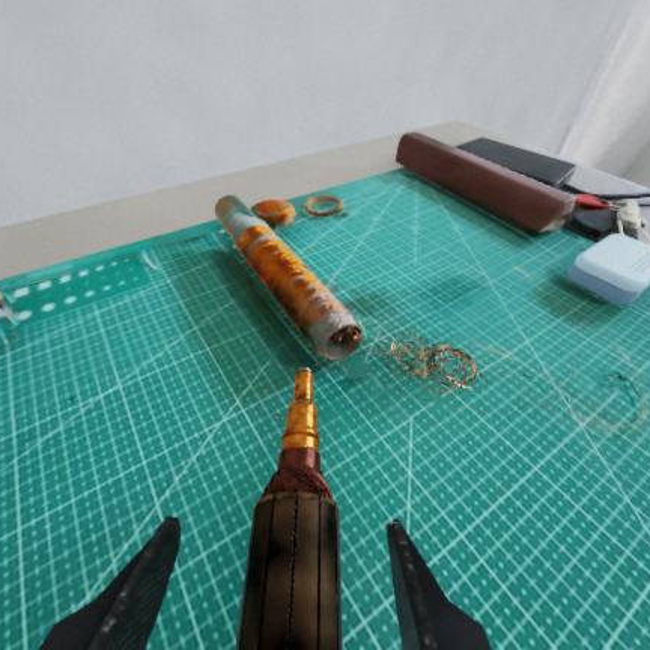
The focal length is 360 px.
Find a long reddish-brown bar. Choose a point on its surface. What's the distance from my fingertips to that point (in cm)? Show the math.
Where the fingertips would meet: at (285, 516), depth ≈ 11.0 cm
Long reddish-brown bar: at (458, 175), depth ≈ 35.0 cm
Forward = object depth - fingertip depth = 35.0 - 11.0 = 24.0 cm
Right of the fingertips ≈ 14.7 cm
Down from the fingertips ≈ -20.6 cm
Straight-line distance = √(forward² + right² + down²) = √(24.0² + 14.7² + (-20.6)²) = 34.9 cm
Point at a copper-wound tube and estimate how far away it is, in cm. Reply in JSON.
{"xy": [316, 318], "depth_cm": 19.4}
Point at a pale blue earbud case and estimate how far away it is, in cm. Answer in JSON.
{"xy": [634, 262], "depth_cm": 24.5}
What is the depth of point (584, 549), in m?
0.140
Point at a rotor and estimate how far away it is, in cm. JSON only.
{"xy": [303, 583], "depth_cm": 10.6}
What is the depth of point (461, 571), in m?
0.135
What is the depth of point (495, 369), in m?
0.203
